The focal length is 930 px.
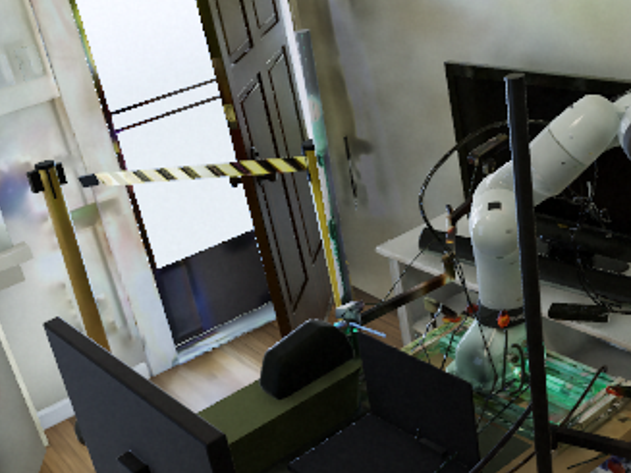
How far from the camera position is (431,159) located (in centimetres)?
340.2

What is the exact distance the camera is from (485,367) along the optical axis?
1882 mm

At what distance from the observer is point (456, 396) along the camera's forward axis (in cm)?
167.6

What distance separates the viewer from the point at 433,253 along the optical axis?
2.906 metres

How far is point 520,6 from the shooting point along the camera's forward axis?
2.753m

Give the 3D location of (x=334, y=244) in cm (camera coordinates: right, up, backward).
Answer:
(4.1, -1.7, -197.5)

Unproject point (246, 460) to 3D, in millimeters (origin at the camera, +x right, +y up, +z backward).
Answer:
(-136, -437, -1800)

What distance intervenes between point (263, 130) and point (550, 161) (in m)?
1.773

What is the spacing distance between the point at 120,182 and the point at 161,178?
15.0cm

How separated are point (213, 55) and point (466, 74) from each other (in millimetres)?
816

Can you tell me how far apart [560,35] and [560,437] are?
1464mm

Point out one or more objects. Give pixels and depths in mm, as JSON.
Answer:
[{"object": "door", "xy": [259, 78], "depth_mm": 3427}]

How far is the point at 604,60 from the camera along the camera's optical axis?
2.549 metres

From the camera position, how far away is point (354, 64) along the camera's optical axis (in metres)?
3.608

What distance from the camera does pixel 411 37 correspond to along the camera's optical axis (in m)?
3.243
